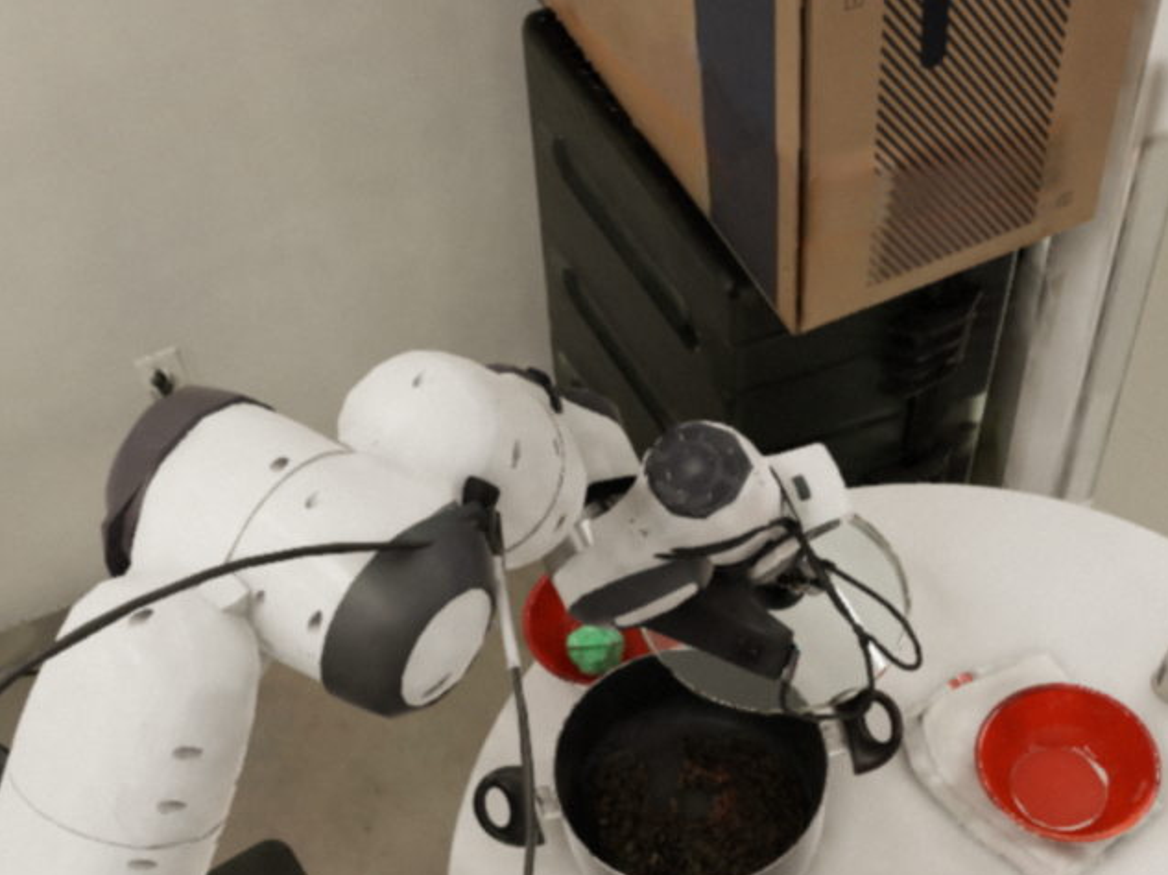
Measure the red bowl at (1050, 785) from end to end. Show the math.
Physical span ≈ 16.4 cm
Endpoints: (974, 763), (1160, 763)
Span in the image = 1160 − 974 = 186 px
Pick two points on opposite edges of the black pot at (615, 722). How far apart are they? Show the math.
Physical span ≈ 25.3 cm
Endpoints: (596, 679), (815, 849)
Span in the image = √((815 − 596)² + (849 − 679)²) = 277 px
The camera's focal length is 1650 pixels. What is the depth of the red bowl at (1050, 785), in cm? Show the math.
Depth = focal length × physical span ÷ span in the image = 1650 × 16.4 ÷ 186 = 145.5 cm
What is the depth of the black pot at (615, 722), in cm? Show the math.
Depth = focal length × physical span ÷ span in the image = 1650 × 25.3 ÷ 277 = 150.7 cm
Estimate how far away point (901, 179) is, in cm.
149.7
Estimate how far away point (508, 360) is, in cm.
254.7
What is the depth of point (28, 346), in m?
2.141
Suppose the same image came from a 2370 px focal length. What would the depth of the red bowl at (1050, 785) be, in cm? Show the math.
Depth = focal length × physical span ÷ span in the image = 2370 × 16.4 ÷ 186 = 209.0 cm
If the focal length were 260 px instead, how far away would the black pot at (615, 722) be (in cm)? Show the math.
Depth = focal length × physical span ÷ span in the image = 260 × 25.3 ÷ 277 = 23.7 cm
